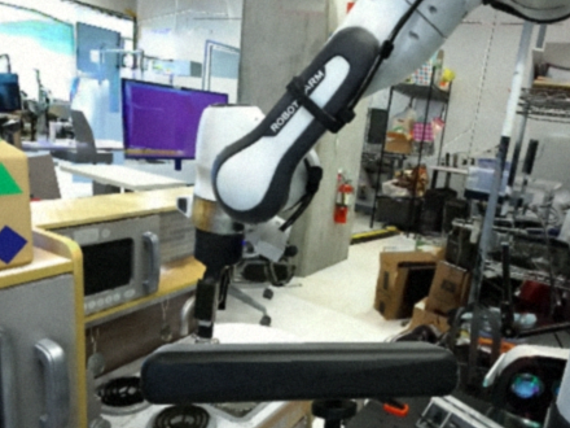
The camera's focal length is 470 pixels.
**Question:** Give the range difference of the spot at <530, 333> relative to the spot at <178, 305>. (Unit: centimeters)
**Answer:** -42 cm

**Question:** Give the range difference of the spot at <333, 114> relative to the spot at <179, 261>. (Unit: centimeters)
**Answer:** -67 cm

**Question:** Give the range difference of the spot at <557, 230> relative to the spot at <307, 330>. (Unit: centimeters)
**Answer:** -90 cm

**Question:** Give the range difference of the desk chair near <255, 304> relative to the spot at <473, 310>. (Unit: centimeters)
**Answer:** 116 cm

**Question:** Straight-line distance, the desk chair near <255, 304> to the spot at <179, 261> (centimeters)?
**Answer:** 158 cm

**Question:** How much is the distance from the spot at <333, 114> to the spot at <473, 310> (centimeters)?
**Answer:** 127 cm

